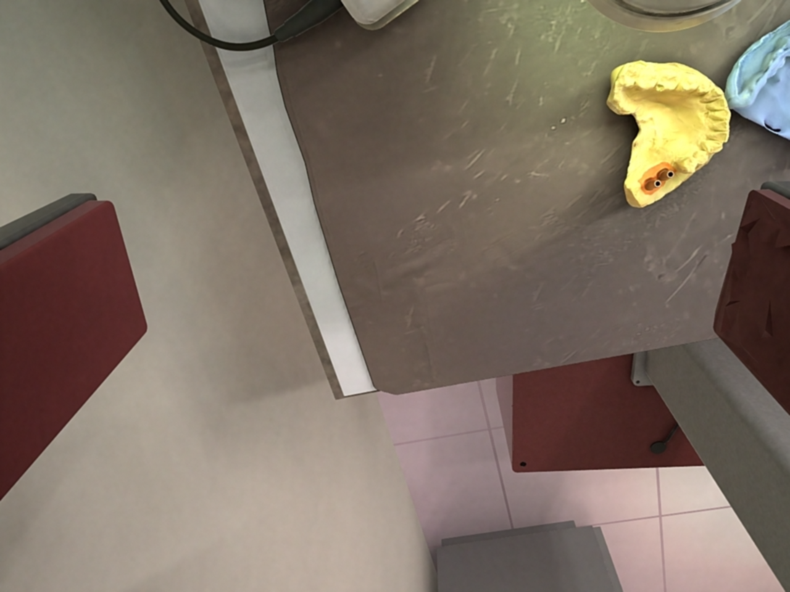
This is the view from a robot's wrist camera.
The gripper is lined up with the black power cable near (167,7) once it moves 12.0 cm to the left and 3.4 cm up.
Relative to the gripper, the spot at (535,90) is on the right.
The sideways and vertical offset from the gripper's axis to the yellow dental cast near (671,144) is 12.7 cm to the right and 2.8 cm down.
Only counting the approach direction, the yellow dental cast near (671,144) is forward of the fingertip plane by 21.8 cm.
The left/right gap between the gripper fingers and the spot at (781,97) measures 17.9 cm to the right.
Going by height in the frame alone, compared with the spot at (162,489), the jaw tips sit higher.
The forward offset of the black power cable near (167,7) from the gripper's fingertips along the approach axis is 21.2 cm.
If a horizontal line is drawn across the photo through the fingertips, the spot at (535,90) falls above it.
